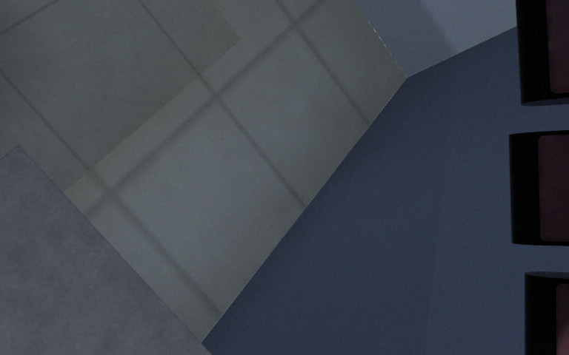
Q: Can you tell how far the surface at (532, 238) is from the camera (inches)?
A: 5.8 inches
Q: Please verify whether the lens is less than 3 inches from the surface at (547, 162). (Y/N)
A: N
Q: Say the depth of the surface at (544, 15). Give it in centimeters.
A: 14.2 centimeters
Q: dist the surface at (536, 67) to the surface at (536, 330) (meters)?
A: 0.059 meters
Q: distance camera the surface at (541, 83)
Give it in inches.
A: 5.6 inches
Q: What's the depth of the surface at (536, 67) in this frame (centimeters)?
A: 14.3 centimeters
